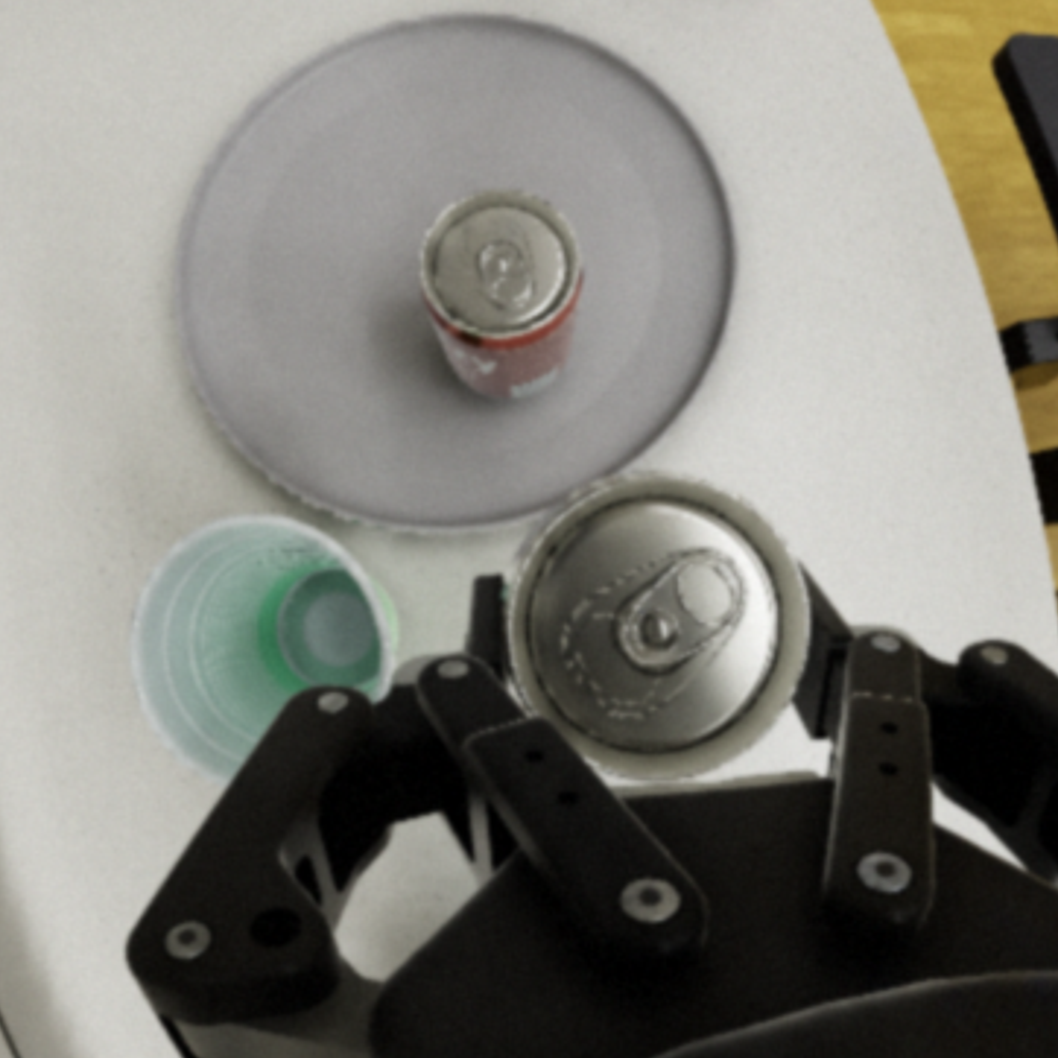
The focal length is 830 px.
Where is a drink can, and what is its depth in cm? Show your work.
Location: (498, 314)
Edge pixels: (420, 293), (581, 293)
Apparent size = 581 − 420 = 161 px
Actual size ≈ 5.3 cm
Distance from the camera = focal length × actual size / apparent size = 830 × 5.3 / 161 = 27.3 cm
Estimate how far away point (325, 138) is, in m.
0.36
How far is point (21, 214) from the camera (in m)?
0.36
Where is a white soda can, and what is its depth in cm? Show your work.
Location: (685, 615)
Edge pixels: (654, 470), (654, 779)
Apparent size = 779 − 470 = 309 px
Actual size ≈ 5.4 cm
Distance from the camera = focal length × actual size / apparent size = 830 × 5.4 / 309 = 14.5 cm
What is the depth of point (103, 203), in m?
0.36
